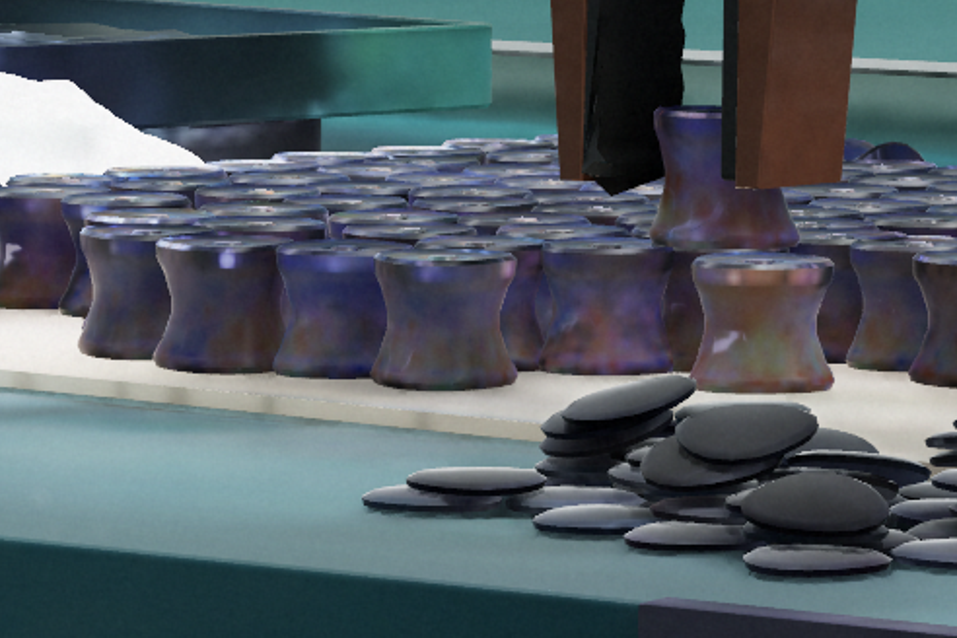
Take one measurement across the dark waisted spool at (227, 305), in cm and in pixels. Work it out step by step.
Real size ≈ 1.8 cm
Edges: (171, 304), (281, 306)
Size in pixels = √((281 − 171)² + (306 − 304)²) = 110 px
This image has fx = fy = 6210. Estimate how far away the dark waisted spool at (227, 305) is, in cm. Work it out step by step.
Distance = focal length × real size ÷ size in pixels = 6210 × 1.8 ÷ 110 = 101.6 cm
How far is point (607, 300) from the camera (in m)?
1.026
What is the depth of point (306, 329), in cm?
101.7
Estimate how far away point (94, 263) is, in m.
1.043
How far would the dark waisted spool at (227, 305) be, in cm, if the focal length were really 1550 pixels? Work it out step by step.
Distance = focal length × real size ÷ size in pixels = 1550 × 1.8 ÷ 110 = 25.4 cm
